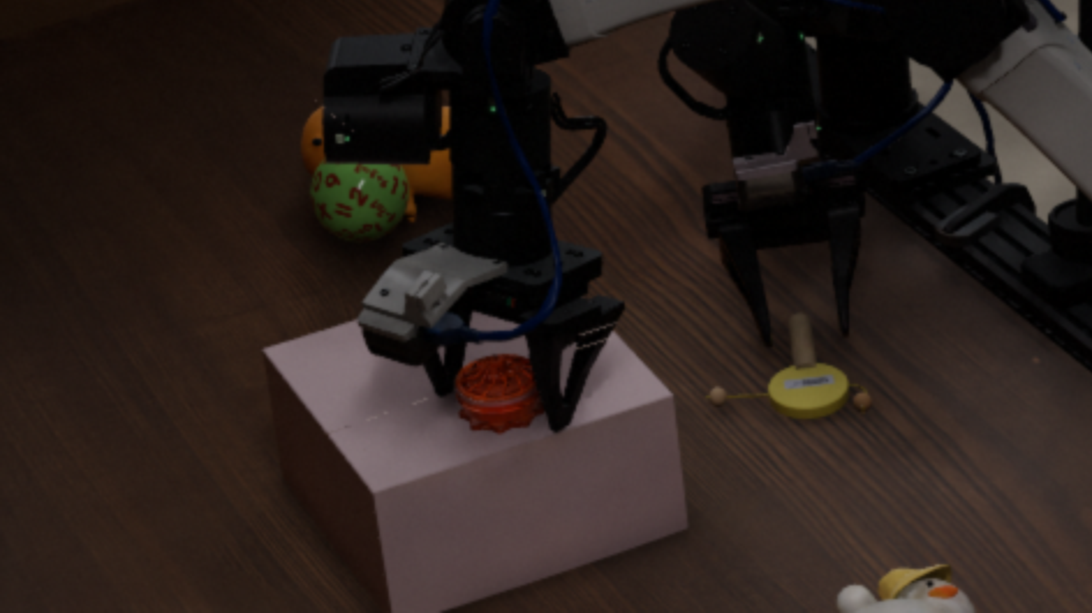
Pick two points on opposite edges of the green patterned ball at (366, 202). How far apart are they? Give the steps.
Real span ~ 6.3 cm
Edge pixels: (312, 199), (406, 205)
Apparent span = sqrt((406 - 312)**2 + (205 - 199)**2) = 94 px
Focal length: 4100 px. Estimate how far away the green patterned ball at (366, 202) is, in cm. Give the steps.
Depth = focal length * real span / apparent span = 4100 * 6.3 / 94 = 274.8 cm
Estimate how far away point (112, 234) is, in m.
2.82
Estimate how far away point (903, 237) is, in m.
2.73
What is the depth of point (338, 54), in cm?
231.4
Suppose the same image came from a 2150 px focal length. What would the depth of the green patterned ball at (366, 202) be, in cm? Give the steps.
Depth = focal length * real span / apparent span = 2150 * 6.3 / 94 = 144.1 cm
